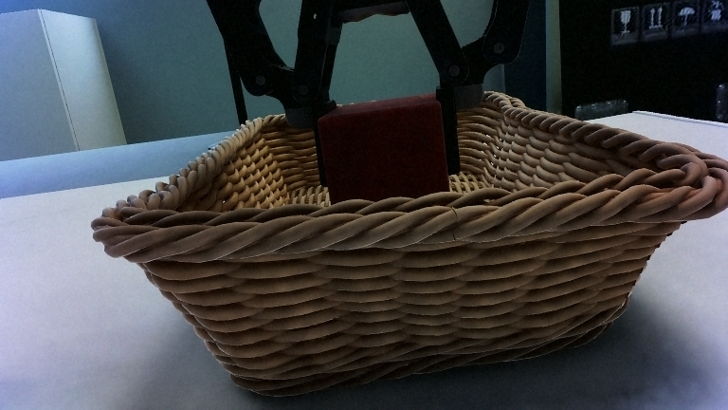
The brown wicker basket at <589, 208> and pixel <358, 182>: distance? No need to be exact.
Answer: 4 inches.
Range to the brown wicker basket at <589, 208>? No need to be exact.
Answer: 5 inches.
Tell me the distance between pixel <252, 329> and pixel <564, 139>. No need to be exact.
Answer: 7 inches.
Find the depth of pixel <66, 390>. No need to be exact.
Answer: 8 inches.
Could you work out the distance between pixel <547, 0> and pixel <66, 390>? No need to be exact.
Answer: 62 inches.
Let me know the depth of pixel <281, 384>. No need to be exact.
Answer: 7 inches.
Which is the more faraway one, pixel <564, 139> or pixel <547, 0>?
Answer: Pixel <547, 0>.
which is nearer, pixel <677, 218> or pixel <252, 329>
Answer: Pixel <677, 218>.
